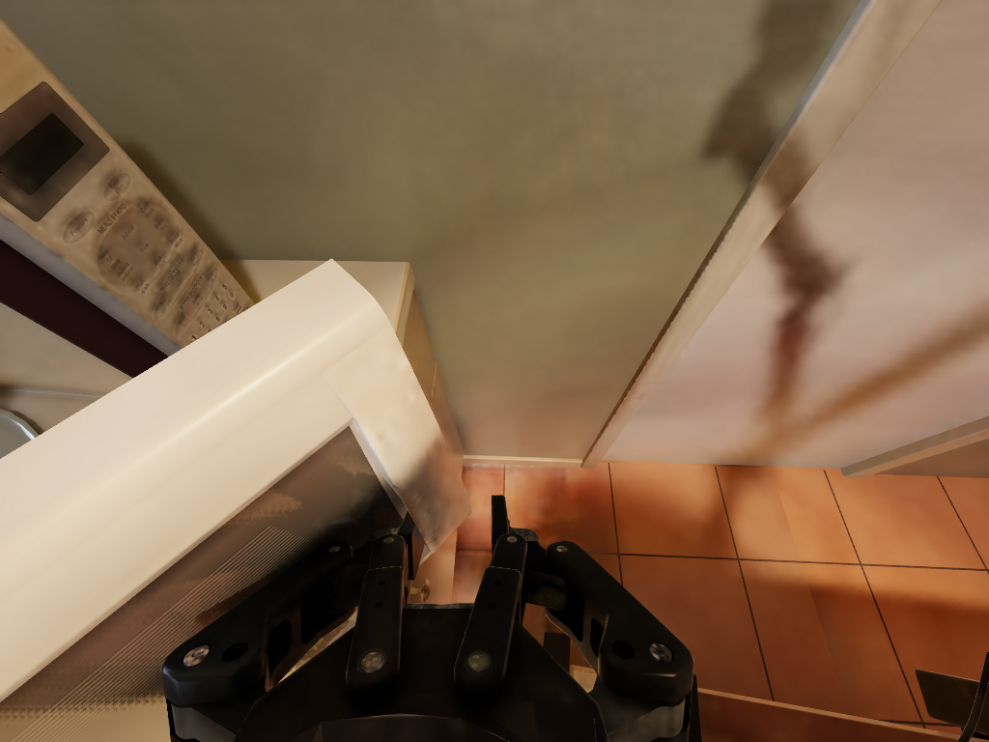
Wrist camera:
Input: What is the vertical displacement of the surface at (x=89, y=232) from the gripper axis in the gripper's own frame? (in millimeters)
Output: up by 153 mm
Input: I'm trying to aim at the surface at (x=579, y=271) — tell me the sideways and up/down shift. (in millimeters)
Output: right by 134 mm, up by 155 mm
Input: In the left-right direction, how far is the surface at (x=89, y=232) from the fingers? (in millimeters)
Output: left by 253 mm
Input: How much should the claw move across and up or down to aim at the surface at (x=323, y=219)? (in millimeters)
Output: left by 194 mm, up by 213 mm
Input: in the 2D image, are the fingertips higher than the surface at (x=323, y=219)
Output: no
